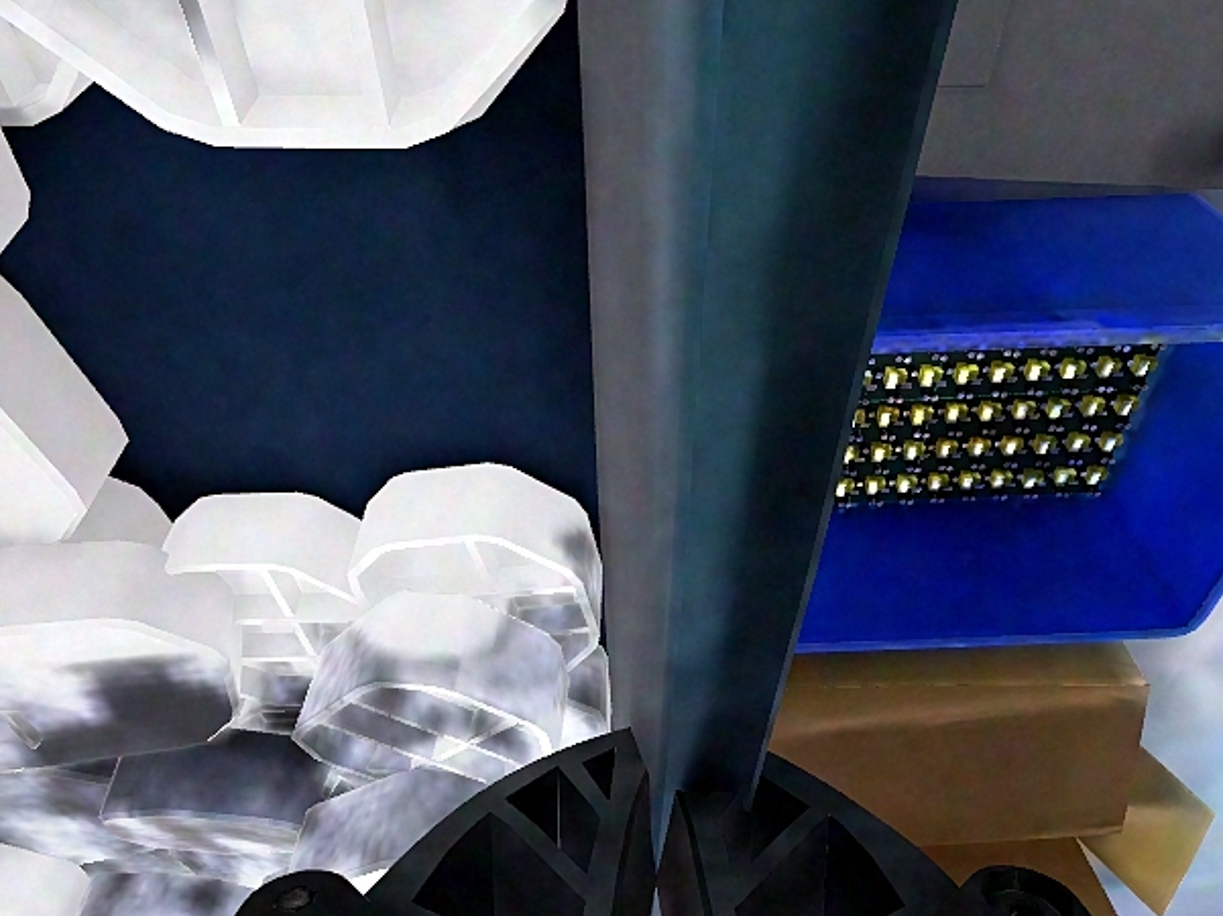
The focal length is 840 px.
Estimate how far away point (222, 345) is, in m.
0.13
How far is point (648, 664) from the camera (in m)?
0.08
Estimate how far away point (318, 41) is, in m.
0.07
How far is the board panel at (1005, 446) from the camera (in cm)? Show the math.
Real span: about 22.7 cm
Edges: (924, 450), (1120, 441)
Span in the image = sqrt((1120 - 924)^2 + (450 - 441)^2) = 196 px
Depth = focal length * real span / span in the image = 840 * 22.7 / 196 = 97.3 cm
